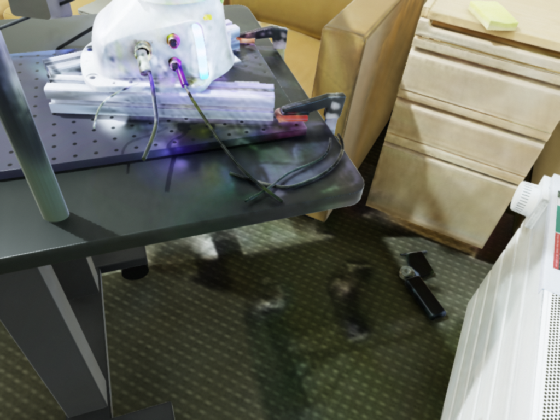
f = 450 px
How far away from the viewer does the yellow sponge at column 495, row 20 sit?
1.00 m

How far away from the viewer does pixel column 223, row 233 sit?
1.49 m

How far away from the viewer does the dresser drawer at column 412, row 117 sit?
1.24 m

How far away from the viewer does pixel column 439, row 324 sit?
1.30 m

